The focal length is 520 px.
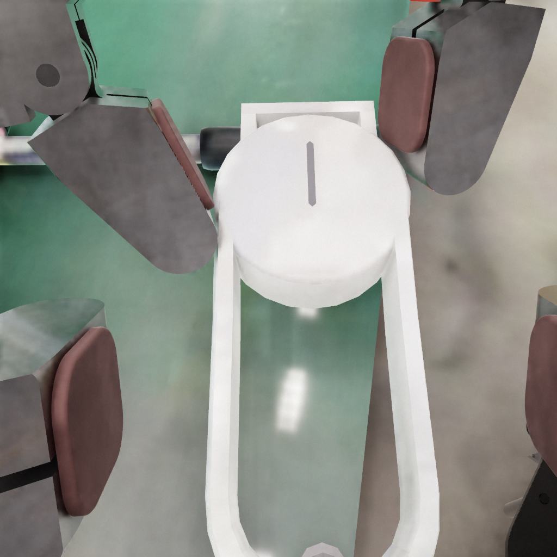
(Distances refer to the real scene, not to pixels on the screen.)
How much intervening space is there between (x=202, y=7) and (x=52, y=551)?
382 millimetres

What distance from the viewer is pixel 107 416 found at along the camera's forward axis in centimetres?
10.4

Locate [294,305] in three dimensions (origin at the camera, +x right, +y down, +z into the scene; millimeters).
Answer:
(5, 9, 166)

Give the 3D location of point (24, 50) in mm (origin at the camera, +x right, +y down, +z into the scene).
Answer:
(-56, -50, 113)

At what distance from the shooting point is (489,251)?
3.753ft

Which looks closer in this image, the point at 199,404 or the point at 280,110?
the point at 280,110

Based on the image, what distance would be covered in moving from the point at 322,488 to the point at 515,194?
1.184 metres

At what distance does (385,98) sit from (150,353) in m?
0.152

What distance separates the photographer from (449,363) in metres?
1.016

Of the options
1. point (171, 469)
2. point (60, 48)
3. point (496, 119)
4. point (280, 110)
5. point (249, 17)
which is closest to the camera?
point (60, 48)

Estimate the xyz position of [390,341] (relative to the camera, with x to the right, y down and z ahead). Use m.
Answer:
(0.033, 0.019, 0.155)

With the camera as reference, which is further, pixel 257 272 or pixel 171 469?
pixel 171 469

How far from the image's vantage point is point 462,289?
1.098m

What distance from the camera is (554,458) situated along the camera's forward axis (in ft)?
0.330

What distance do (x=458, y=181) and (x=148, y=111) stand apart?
0.300 ft

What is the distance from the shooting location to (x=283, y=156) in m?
0.163

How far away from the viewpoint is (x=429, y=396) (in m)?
0.983

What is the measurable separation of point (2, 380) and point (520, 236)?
4.057 feet

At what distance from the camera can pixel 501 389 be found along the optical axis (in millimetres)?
985

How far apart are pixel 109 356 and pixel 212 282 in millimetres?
153

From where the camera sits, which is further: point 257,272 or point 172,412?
point 172,412

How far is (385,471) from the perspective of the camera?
91.8cm

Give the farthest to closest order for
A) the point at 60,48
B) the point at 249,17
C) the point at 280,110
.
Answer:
the point at 249,17 > the point at 280,110 > the point at 60,48
